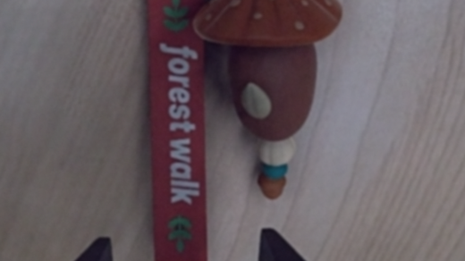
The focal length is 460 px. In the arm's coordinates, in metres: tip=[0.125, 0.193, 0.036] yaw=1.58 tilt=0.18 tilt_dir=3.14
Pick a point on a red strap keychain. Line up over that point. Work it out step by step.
Red strap keychain: at (254, 6)
Where the gripper would land: (186, 200)
Gap right in the image: about 0.016 m
Gap up in the image: about 0.058 m
Image right, in the arm's axes = (cos(yaw), sin(yaw)) = (cos(1.58), sin(1.58)) = (-0.009, 1.000)
Image up, in the arm's axes = (-sin(yaw), cos(yaw)) = (-1.000, -0.009)
Move = gap right * image right + gap up * image up = 0.016 * (-0.009, 1.000) + 0.058 * (-1.000, -0.009) = (-0.058, 0.015) m
Goal = tip + move = (0.125, 0.193) + (-0.058, 0.015) = (0.067, 0.208) m
Length of the move = sqrt((-0.058)^2 + 0.015^2) = 0.060 m
Already lined up (within 0.02 m)? 0.060 >= 0.02, so no
